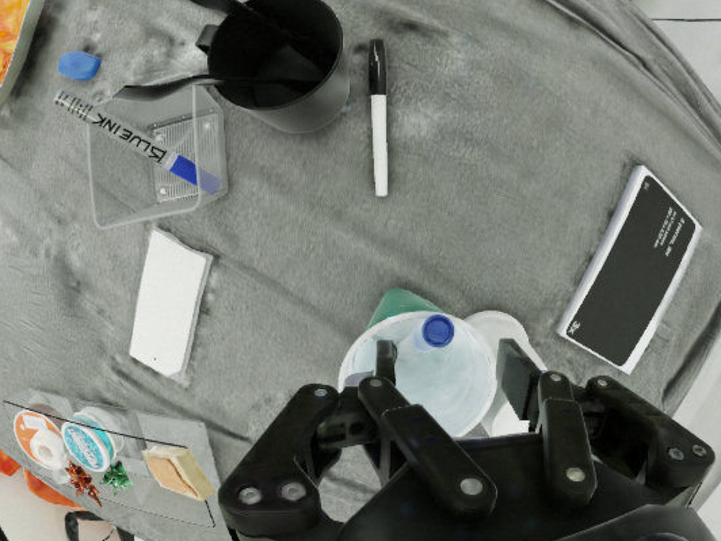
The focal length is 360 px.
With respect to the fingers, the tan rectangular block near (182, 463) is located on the left.
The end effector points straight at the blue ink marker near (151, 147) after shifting 206 millimetres to the left and 123 millimetres up.
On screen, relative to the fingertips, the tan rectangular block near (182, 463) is lower.
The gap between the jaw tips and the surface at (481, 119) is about 220 millimetres.
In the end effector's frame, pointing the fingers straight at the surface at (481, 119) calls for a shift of 58 millimetres to the right and 142 millimetres up.
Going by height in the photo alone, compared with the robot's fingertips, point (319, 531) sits lower.
